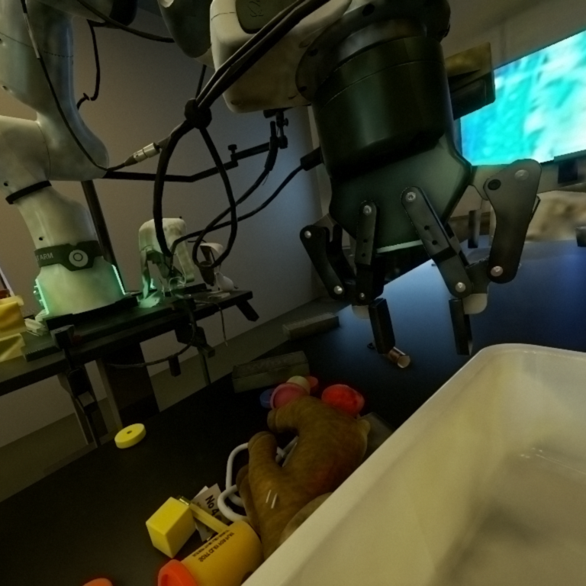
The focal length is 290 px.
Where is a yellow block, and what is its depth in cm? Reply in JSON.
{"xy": [167, 520], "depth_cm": 23.5}
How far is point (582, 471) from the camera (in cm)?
23.6
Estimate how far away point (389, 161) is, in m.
0.166
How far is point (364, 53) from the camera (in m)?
0.138
